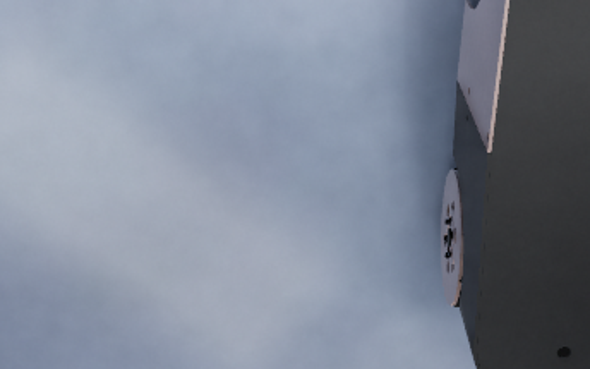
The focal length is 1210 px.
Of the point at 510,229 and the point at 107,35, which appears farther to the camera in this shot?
the point at 107,35

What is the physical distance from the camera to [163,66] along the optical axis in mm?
1224

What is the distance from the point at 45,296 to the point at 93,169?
0.534ft

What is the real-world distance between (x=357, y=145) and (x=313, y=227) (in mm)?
105

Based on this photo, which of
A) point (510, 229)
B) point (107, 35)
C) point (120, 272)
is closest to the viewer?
point (510, 229)

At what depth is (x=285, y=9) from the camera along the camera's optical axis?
120.2 cm

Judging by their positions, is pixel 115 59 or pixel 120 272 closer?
pixel 115 59

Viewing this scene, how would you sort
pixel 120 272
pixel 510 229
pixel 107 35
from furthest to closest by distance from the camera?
pixel 120 272, pixel 107 35, pixel 510 229

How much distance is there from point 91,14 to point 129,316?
1.120 ft

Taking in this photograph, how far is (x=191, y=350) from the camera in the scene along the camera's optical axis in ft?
4.449

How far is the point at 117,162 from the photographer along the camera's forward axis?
1264mm

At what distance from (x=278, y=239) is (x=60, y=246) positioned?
23.4 centimetres

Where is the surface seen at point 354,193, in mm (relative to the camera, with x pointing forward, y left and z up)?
(1281, -63, -9)

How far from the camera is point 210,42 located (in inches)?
47.81

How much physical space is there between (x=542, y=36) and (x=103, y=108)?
0.482 metres

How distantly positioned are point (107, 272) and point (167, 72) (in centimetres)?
23.8

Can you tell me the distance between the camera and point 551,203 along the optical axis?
1.019 meters

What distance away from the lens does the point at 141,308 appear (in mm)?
1333

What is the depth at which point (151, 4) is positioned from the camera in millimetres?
1199

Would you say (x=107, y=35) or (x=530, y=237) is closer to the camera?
(x=530, y=237)

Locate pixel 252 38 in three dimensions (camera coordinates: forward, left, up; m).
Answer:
(1.213, 0.042, 0.145)

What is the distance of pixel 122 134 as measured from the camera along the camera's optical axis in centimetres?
125.2

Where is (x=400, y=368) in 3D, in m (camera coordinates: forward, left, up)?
(1.368, -0.120, -0.208)
